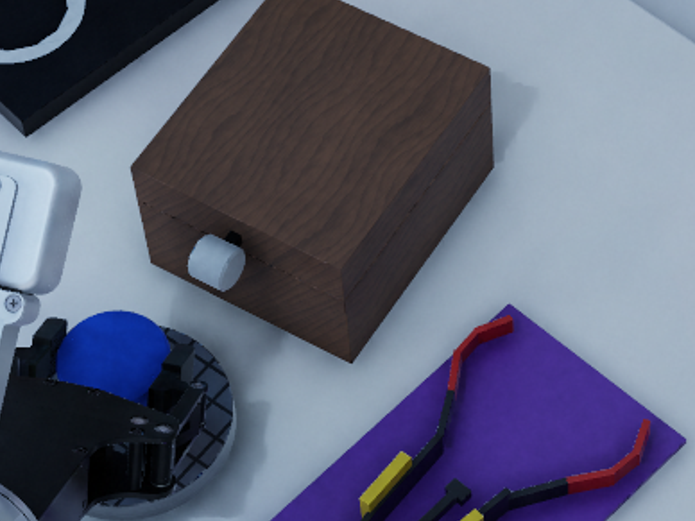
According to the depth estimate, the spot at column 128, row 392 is 105.7 cm from the camera.
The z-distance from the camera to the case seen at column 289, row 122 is 110.7 cm.
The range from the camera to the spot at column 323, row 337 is 111.7 cm.
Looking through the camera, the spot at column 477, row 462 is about 108.9 cm away.
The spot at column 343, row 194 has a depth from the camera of 108.5 cm.
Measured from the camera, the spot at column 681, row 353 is 111.5 cm away.
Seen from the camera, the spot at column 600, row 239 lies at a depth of 114.9 cm.
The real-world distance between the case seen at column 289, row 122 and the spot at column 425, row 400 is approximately 12.2 cm.
